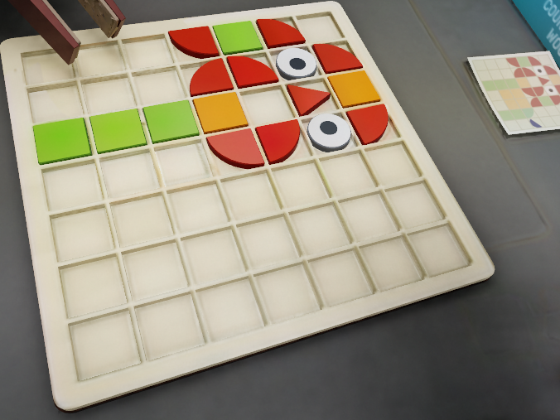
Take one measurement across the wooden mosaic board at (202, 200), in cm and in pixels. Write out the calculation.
Physical span ≈ 21.8 cm
Endpoints: (27, 228), (435, 165)
Apparent span = sqrt((435 - 27)^2 + (228 - 165)^2) = 413 px
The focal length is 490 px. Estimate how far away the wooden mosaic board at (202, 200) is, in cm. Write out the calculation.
Depth = focal length * physical span / apparent span = 490 * 21.8 / 413 = 25.9 cm
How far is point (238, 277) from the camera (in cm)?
23.8
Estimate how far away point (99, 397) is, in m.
0.205
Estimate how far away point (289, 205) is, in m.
0.265
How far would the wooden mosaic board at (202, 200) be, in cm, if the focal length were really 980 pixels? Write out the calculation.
Depth = focal length * physical span / apparent span = 980 * 21.8 / 413 = 51.7 cm
